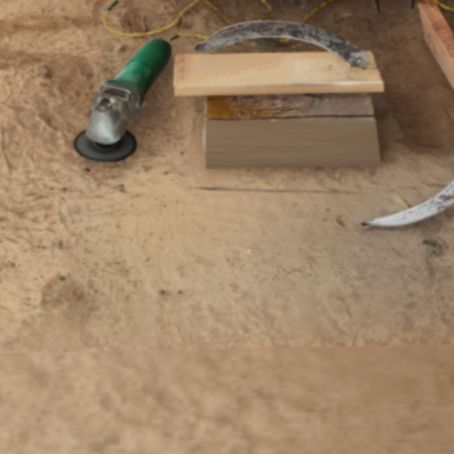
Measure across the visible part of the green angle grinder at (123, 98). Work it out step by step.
Actual span ~ 8.3 cm
Opposite edges: (97, 87), (143, 107)
Span in pixels = sqrt((143 - 97)**2 + (107 - 87)**2) = 50 px
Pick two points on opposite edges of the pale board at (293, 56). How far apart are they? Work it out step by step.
Actual span ~ 33.3 cm
Opposite edges: (174, 59), (372, 55)
Span in pixels = sqrt((372 - 174)**2 + (59 - 55)**2) = 198 px
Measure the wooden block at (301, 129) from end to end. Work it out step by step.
Actual span ~ 28.8 cm
Opposite edges: (202, 132), (376, 128)
Span in pixels = sqrt((376 - 202)**2 + (132 - 128)**2) = 174 px
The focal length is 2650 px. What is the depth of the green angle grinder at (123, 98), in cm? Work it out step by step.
Distance = focal length * actual span / span in pixels = 2650 * 8.3 / 50 = 439.9 cm
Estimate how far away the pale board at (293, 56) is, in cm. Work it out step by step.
Distance = focal length * actual span / span in pixels = 2650 * 33.3 / 198 = 445.7 cm
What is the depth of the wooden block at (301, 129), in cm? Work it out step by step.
Distance = focal length * actual span / span in pixels = 2650 * 28.8 / 174 = 438.6 cm
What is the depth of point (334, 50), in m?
4.409
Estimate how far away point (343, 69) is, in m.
4.430
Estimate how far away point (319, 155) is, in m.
4.427
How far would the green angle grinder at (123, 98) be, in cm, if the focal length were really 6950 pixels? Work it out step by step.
Distance = focal length * actual span / span in pixels = 6950 * 8.3 / 50 = 1153.7 cm
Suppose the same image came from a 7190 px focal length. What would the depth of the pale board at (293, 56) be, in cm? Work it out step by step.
Distance = focal length * actual span / span in pixels = 7190 * 33.3 / 198 = 1209.2 cm
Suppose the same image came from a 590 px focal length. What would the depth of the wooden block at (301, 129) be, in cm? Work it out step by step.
Distance = focal length * actual span / span in pixels = 590 * 28.8 / 174 = 97.7 cm
